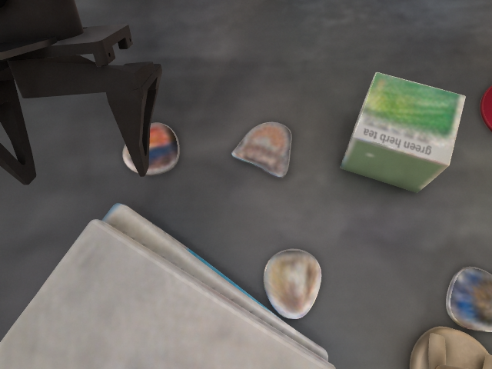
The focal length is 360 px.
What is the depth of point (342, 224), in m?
0.372
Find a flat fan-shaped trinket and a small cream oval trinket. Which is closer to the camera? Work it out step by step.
Flat fan-shaped trinket: pixel (266, 148), depth ≈ 40.3 cm
Small cream oval trinket: pixel (302, 272), depth ≈ 35.4 cm
Comparison: 35.4 < 40.3
Closer to the camera: small cream oval trinket
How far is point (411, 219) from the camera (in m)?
0.369
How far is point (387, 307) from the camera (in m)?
0.341
